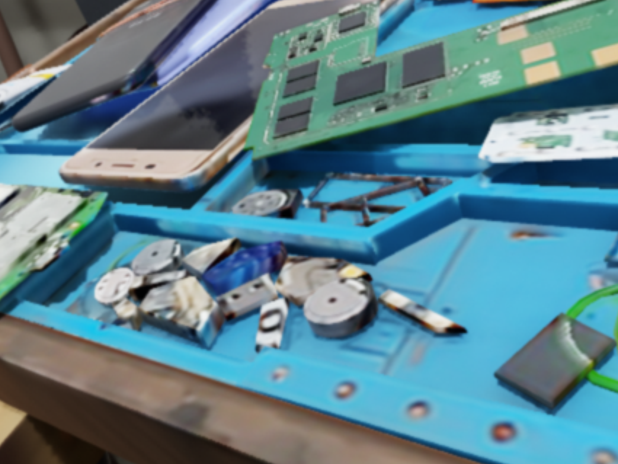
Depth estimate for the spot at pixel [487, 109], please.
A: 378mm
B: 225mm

B: 225mm

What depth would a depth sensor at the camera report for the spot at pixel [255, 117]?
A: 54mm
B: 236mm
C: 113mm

B: 236mm

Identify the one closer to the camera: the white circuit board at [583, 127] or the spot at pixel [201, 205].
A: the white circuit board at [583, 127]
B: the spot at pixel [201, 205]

A: the white circuit board at [583, 127]

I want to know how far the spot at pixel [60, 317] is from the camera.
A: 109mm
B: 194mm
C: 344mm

B: 194mm

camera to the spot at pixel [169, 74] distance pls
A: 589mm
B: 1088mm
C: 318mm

C: 318mm

